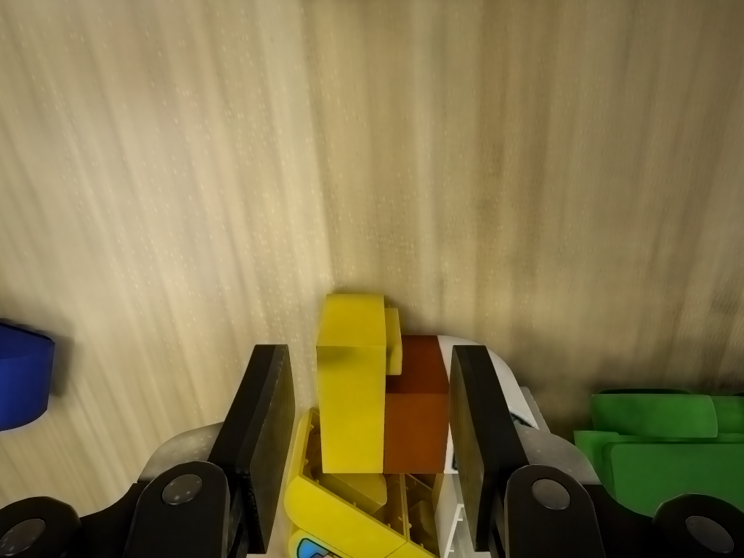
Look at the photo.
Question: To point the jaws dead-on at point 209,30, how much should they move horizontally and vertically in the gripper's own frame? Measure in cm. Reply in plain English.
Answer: Shift it 4.2 cm left and 7.8 cm up.

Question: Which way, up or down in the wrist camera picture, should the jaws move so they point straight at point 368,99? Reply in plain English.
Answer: Go up.

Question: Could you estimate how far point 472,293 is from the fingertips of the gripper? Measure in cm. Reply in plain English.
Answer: My estimate: 5.6 cm.

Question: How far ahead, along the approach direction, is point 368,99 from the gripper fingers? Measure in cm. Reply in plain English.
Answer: Still 4.4 cm.

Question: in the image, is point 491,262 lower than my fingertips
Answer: No.

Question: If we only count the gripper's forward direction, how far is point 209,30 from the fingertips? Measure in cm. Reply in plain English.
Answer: 4.4 cm or so.

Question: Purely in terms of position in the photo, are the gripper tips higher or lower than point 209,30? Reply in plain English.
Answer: In the photo, the gripper tips appear lower than point 209,30.

